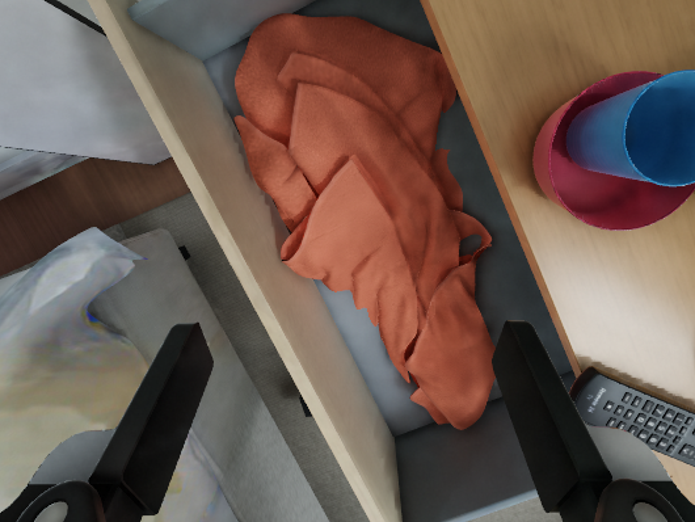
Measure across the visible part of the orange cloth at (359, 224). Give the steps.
True size ≈ 28.4 cm
Opposite edges: (284, 242), (462, 200)
Size in pixels = √((462 − 284)² + (242 − 200)²) = 183 px
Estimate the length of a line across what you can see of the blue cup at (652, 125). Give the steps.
True size ≈ 7.2 cm
Opposite edges: (636, 86), (677, 186)
Size in pixels = √((677 − 636)² + (186 − 86)²) = 108 px
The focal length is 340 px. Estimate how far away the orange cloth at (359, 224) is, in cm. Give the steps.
Distance from the camera = focal length × true size / size in pixels = 340 × 28.4 / 183 = 52.8 cm
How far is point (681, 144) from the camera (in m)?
0.252
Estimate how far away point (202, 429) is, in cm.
78.2
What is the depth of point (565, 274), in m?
0.321
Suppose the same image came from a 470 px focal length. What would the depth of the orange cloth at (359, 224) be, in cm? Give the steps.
Distance from the camera = focal length × true size / size in pixels = 470 × 28.4 / 183 = 72.9 cm
